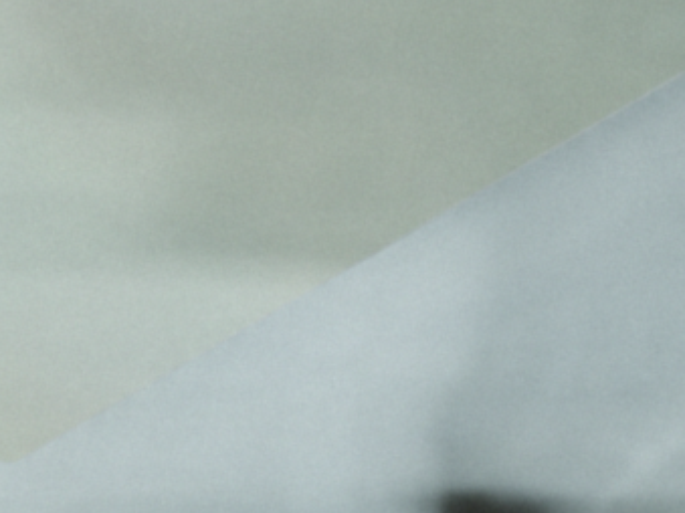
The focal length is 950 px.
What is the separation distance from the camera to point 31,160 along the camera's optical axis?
79mm

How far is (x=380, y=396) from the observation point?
0.108m

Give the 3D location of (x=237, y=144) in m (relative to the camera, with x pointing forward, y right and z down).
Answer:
(0.077, -0.008, -0.009)

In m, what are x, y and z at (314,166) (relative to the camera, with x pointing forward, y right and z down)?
(0.078, -0.002, -0.007)

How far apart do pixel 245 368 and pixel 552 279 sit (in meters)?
0.035

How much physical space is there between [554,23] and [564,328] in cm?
4.0

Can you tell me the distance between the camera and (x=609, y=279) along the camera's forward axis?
92mm

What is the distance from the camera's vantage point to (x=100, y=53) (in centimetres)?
7.1

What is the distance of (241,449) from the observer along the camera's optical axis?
0.117 meters

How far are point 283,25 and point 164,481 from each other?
7.4 centimetres

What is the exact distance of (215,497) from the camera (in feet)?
0.411

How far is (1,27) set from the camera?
0.070 metres

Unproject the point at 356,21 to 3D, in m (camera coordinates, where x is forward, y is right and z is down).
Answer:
(0.068, 0.001, -0.016)

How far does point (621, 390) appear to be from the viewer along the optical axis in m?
0.105

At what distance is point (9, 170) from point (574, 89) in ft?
0.151

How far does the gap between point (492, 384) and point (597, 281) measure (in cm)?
1.9

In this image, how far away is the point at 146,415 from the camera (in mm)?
112
